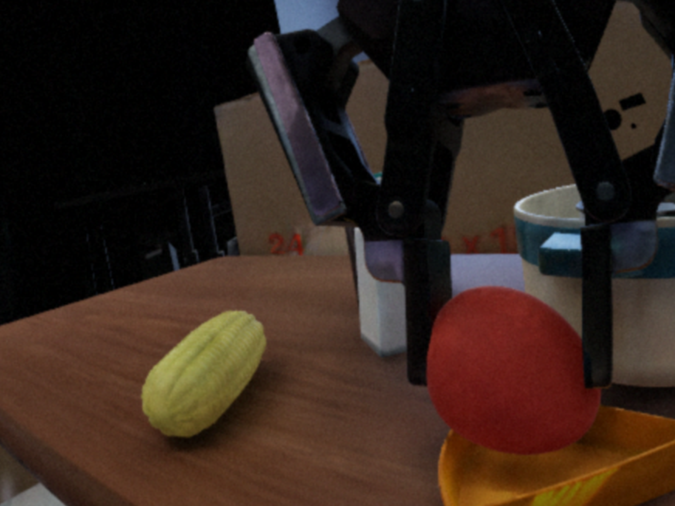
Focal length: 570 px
- straight-line distance the point at [403, 98] to the maize at [195, 378]: 12 centimetres.
- camera depth of the maize at [195, 378]: 19 centimetres.
- the point at [251, 328] distance from lens: 25 centimetres.
- the red tomato at [527, 367] distance from viewpoint: 12 centimetres.
- closer to camera (the point at [403, 98] vs the point at [161, 335]): The point at [403, 98].
- additional distance the point at [195, 437] beyond the point at [155, 486]: 3 centimetres.
- the point at [384, 492] depth value: 15 centimetres.
- distance from the point at [251, 328] to the red tomato at [527, 367]: 15 centimetres.
